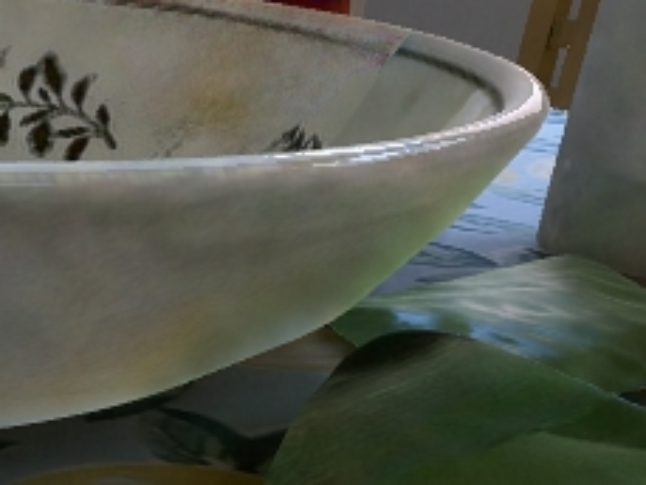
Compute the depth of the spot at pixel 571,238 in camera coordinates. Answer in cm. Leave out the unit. 44.5
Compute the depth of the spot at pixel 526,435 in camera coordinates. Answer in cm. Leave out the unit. 22.4
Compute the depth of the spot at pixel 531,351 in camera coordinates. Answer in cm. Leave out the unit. 31.8
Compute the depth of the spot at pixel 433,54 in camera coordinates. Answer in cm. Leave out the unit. 37.3
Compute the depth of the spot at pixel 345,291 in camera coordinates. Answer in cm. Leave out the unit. 24.8
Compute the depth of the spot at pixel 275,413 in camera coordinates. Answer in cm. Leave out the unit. 29.1
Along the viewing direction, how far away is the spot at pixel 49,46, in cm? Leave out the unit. 45.6
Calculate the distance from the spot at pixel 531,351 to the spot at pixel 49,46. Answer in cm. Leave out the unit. 21.7
